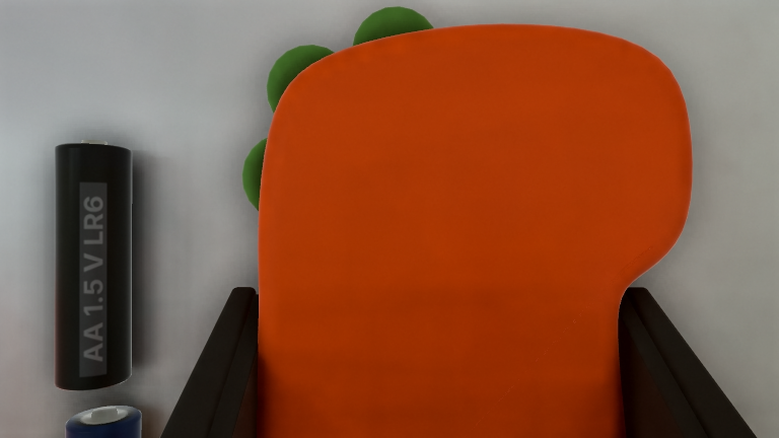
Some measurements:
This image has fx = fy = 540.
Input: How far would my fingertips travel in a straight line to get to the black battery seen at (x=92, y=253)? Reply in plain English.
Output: 69 mm in a straight line.
